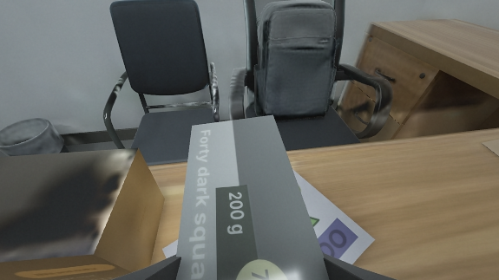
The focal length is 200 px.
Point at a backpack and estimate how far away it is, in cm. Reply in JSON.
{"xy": [296, 67], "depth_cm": 80.9}
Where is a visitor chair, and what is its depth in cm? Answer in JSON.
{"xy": [167, 34], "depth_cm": 90.7}
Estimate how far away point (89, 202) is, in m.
0.153
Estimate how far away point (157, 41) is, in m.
0.914
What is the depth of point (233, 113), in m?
0.708
